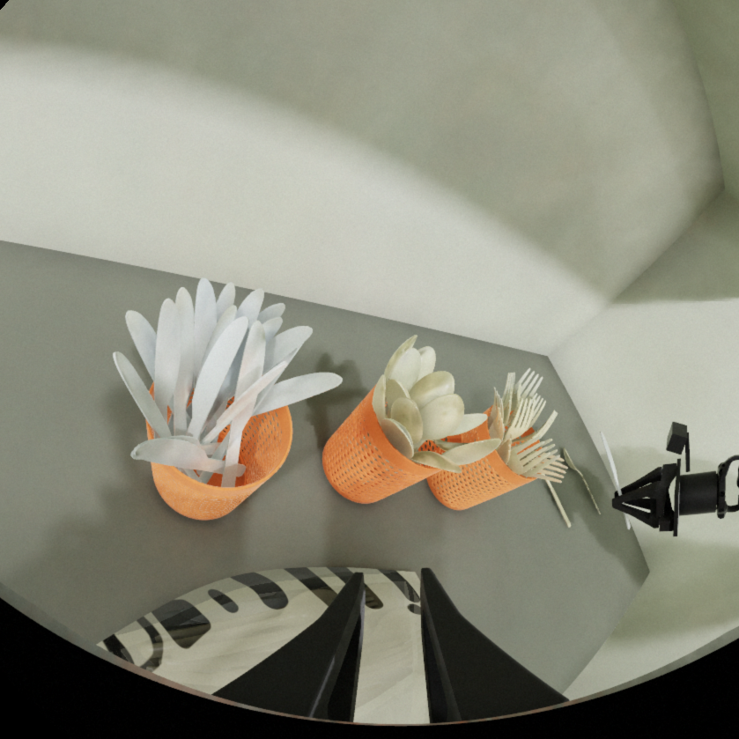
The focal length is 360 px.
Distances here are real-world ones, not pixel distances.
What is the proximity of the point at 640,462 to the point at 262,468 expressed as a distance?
75.8 cm

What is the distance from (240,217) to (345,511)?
1.029 ft

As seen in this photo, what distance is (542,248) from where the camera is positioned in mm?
490

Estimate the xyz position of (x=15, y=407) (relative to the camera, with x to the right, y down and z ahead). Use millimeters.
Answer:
(-295, 40, 194)

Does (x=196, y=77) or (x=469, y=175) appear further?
(x=469, y=175)

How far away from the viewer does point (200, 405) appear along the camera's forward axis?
20.8 cm

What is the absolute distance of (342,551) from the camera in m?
0.296

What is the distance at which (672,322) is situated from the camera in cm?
56.4

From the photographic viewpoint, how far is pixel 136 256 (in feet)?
1.089

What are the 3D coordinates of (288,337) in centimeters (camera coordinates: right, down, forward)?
(-5.0, -1.9, 21.7)

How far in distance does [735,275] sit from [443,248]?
647mm

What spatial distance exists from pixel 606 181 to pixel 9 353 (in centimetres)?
74.6

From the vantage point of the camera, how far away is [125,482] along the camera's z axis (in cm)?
22.9

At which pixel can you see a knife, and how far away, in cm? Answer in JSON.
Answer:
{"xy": [161, 430], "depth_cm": 18.3}

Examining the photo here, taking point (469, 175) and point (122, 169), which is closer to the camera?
point (122, 169)

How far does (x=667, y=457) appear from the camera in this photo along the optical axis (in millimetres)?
549

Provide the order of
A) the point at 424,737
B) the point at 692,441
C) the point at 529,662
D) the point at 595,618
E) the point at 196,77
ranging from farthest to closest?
the point at 692,441, the point at 595,618, the point at 529,662, the point at 196,77, the point at 424,737

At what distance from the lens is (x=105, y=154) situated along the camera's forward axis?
0.742 ft
